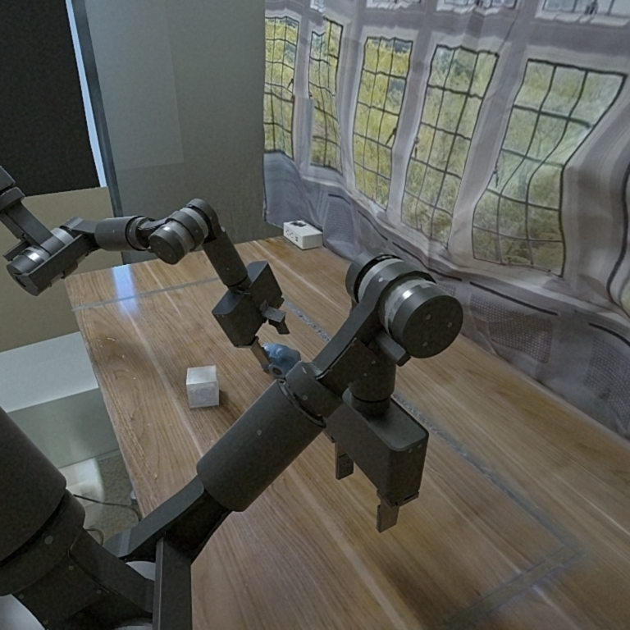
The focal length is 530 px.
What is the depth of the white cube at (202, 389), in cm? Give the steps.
Real span ≈ 7.3 cm
Endpoints: (200, 366), (204, 406)
Span in pixels = √((204 - 200)² + (406 - 366)²) = 40 px
Distance from the camera = focal length × real span / span in pixels = 530 × 7.3 / 40 = 96.7 cm
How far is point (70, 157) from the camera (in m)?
2.365
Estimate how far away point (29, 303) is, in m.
2.510
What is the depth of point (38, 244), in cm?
96.1
